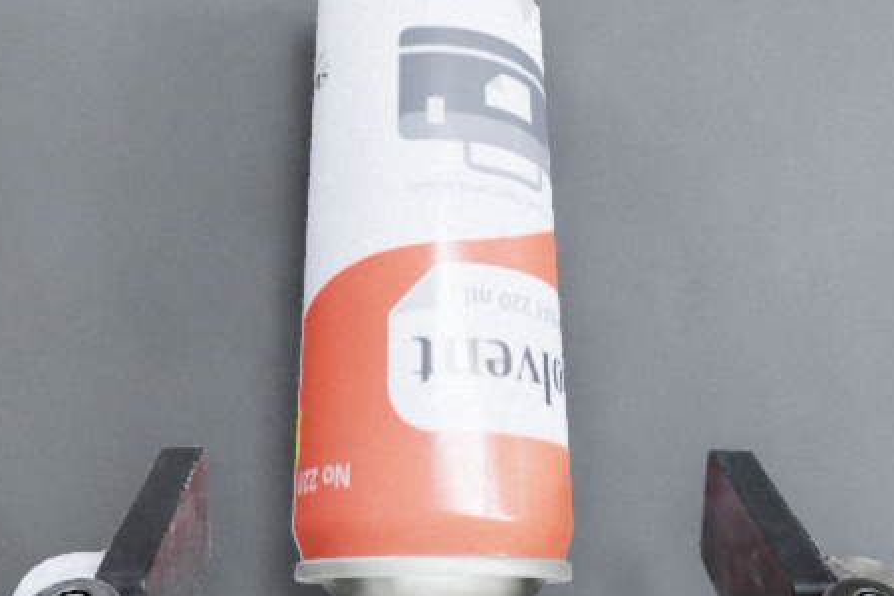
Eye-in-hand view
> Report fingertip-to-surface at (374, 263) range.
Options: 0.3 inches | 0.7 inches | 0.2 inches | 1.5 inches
1.5 inches
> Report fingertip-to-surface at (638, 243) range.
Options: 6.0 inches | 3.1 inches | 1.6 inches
3.1 inches
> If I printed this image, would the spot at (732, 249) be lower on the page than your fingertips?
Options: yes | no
no
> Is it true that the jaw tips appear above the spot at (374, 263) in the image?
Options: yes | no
no
